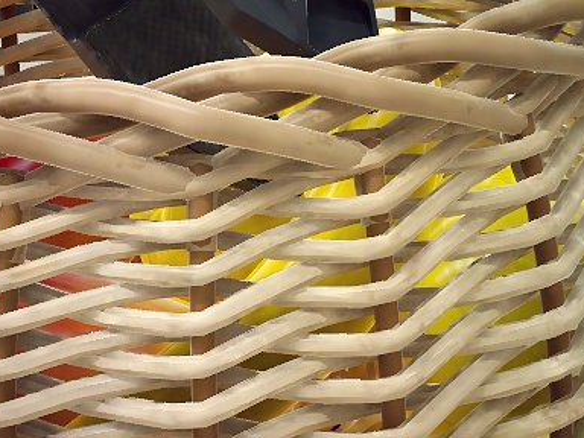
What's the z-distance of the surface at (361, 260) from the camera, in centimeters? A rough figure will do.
32 cm
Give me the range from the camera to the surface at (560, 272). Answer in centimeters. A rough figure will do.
34 cm
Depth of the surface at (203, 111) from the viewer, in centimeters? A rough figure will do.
31 cm
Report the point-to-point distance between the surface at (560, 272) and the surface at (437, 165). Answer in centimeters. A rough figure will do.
3 cm
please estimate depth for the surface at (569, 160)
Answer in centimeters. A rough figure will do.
34 cm
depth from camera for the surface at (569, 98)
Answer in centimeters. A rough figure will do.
34 cm
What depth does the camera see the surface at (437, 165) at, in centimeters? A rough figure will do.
33 cm
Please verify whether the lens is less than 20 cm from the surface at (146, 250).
No
